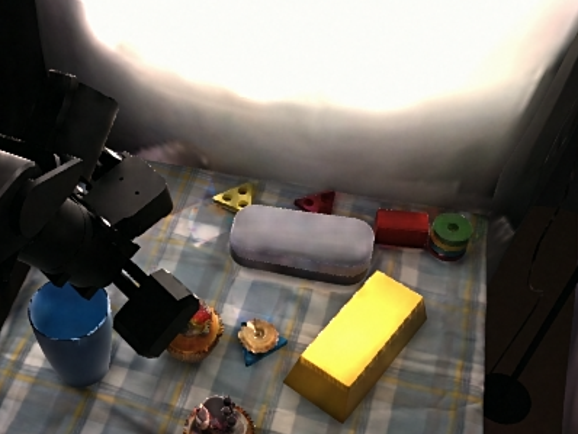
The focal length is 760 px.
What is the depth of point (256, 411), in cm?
76.3
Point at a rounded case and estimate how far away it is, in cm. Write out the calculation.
Pixel: (265, 241)
Endpoints: (231, 235), (371, 255)
Span in the image = √((371 − 231)² + (255 − 235)²) = 141 px
Real span ≈ 15.7 cm
Depth = focal length × real span / span in the image = 760 × 15.7 / 141 = 84.6 cm
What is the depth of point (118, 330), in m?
0.60
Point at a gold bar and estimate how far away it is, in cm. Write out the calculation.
Pixel: (384, 306)
Endpoints: (312, 402), (405, 286)
Span in the image = √((405 − 312)² + (402 − 286)²) = 149 px
Real span ≈ 15.8 cm
Depth = focal length × real span / span in the image = 760 × 15.8 / 149 = 80.6 cm
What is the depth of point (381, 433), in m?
0.75
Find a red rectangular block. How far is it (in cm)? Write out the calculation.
Pixel: (398, 232)
Endpoints: (373, 225), (428, 231)
Span in the image = √((428 − 373)² + (231 − 225)²) = 55 px
Real span ≈ 6.1 cm
Depth = focal length × real span / span in the image = 760 × 6.1 / 55 = 84.3 cm
